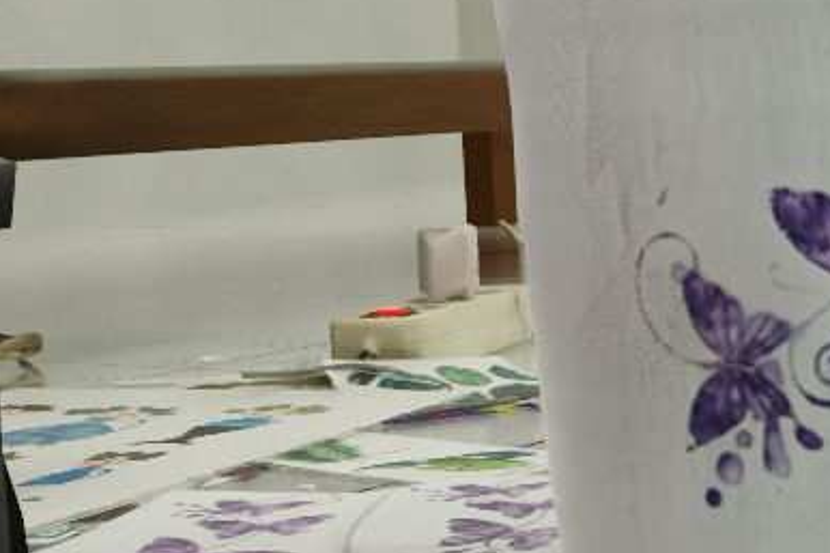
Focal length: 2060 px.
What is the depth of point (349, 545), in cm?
75.7
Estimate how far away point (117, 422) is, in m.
1.110
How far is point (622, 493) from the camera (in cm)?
51.2
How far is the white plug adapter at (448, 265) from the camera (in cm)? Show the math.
Real span ≈ 4.9 cm
Opposite edges: (448, 225), (448, 301)
Span in pixels = 301 - 225 = 76 px
Depth = focal length * real span / span in pixels = 2060 * 4.9 / 76 = 132.8 cm
